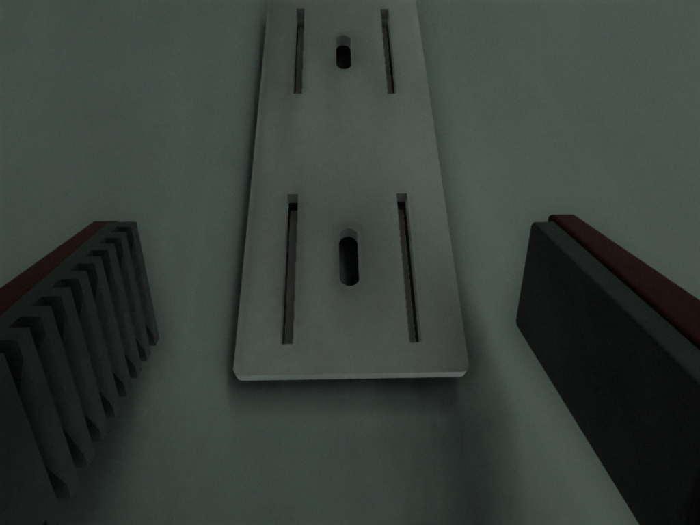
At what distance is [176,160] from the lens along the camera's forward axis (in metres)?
0.118

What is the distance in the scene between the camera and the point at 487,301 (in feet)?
0.332

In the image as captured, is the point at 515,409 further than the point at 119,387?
Yes

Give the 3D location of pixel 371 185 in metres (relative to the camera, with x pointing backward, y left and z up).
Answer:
(-0.106, -0.005, 0.016)

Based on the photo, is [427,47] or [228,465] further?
[427,47]

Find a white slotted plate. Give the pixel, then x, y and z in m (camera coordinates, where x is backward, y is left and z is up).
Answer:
(335, 132), at (-0.113, 0.003, 0.029)

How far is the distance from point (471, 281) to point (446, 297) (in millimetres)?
13

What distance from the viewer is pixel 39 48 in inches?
5.39

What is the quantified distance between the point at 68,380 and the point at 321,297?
0.154ft

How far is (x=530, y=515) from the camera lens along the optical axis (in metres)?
0.082

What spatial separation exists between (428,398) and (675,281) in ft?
0.193

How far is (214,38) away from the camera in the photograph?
140mm

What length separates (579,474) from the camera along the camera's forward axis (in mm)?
85

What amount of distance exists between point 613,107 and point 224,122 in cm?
10.0

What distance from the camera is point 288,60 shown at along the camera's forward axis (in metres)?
0.125

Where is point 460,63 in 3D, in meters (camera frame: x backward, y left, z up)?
(-0.137, -0.030, 0.054)

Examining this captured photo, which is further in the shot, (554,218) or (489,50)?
(489,50)

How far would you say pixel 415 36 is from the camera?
0.428 ft
